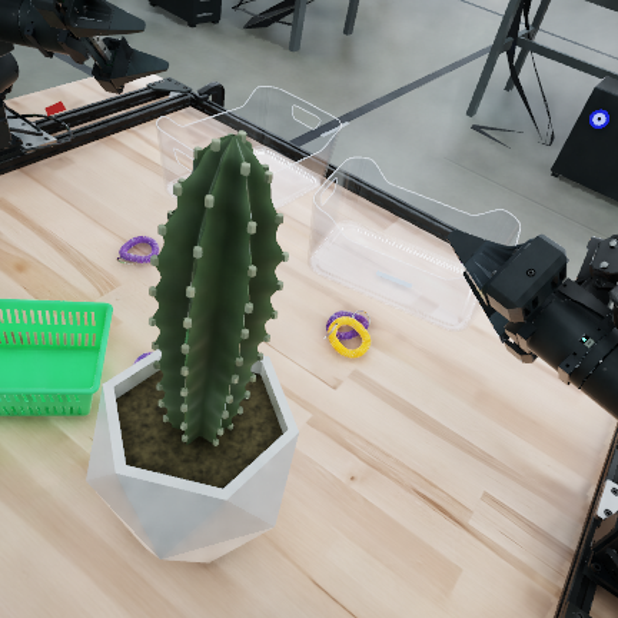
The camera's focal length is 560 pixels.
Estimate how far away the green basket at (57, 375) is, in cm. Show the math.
True span ≈ 11.5 cm
Edge pixels: (6, 416), (10, 299)
Span in the image = √((10 − 6)² + (416 − 299)²) = 117 px
Distance from the camera = focal length × true span / span in the image = 560 × 11.5 / 117 = 55.0 cm
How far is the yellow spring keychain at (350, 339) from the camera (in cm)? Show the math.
True span ≈ 5.4 cm
Edge pixels: (332, 321), (364, 353)
Span in the image = √((364 − 332)² + (353 − 321)²) = 45 px
Distance from the camera = focal length × true span / span in the image = 560 × 5.4 / 45 = 67.2 cm
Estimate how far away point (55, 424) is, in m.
0.536
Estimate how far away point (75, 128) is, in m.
0.923
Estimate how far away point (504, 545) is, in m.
0.528
